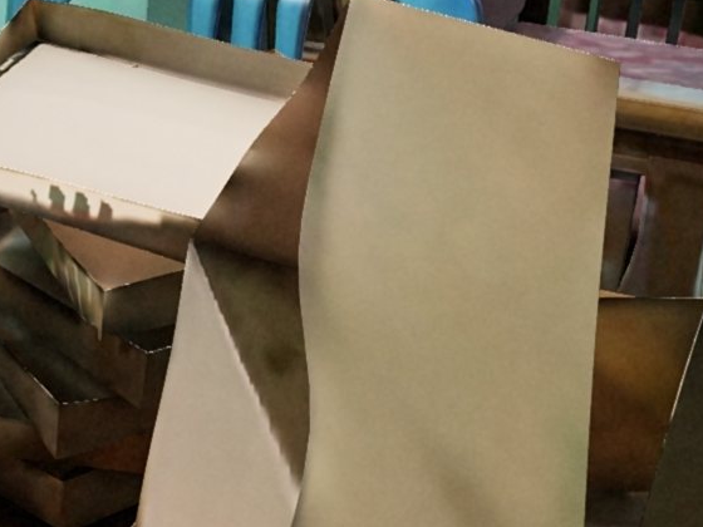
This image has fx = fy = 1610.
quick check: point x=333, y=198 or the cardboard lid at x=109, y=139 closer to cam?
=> Point x=333, y=198
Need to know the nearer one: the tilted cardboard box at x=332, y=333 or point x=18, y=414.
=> The tilted cardboard box at x=332, y=333
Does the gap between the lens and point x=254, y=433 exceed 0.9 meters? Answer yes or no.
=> No
